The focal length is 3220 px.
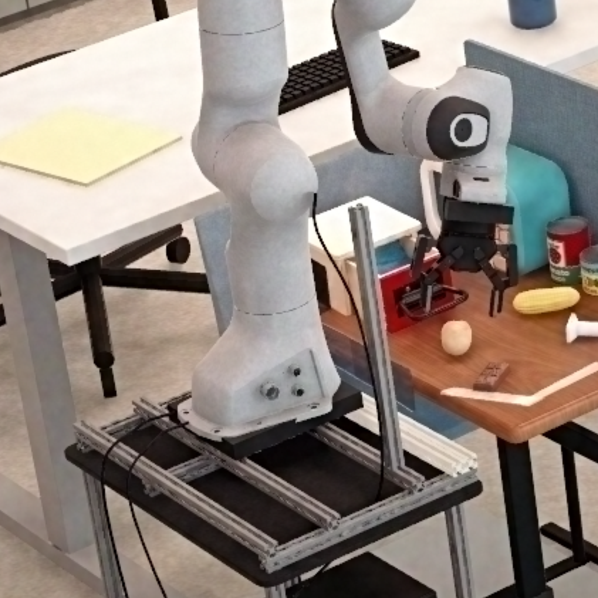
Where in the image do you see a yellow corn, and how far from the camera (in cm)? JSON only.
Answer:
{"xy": [558, 296], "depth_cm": 449.3}

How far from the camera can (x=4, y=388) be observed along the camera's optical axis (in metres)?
6.084

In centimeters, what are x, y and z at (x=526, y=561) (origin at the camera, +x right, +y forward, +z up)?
(35.4, 502.5, -40.9)

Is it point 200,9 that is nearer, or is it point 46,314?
point 200,9

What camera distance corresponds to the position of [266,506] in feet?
13.655

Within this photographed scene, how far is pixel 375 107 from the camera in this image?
4.343 m

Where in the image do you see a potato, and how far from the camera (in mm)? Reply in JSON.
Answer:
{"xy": [450, 335], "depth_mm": 4406}

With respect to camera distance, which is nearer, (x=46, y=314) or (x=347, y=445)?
(x=347, y=445)

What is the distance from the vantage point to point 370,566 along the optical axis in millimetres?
4312

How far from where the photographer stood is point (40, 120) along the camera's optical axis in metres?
5.288

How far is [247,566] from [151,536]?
4.791 ft

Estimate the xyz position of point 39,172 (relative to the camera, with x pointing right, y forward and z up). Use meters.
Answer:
(-0.411, 5.085, 0.200)

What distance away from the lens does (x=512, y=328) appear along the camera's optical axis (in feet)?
14.694

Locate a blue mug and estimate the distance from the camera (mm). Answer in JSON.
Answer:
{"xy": [541, 7], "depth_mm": 5354}

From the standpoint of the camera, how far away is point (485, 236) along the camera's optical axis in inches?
173.29

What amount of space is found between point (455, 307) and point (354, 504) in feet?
1.721

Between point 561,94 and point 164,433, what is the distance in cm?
79.8

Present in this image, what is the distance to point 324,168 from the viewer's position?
4751 millimetres

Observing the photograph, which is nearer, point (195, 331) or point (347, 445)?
point (347, 445)

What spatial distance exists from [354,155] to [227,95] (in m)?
0.699
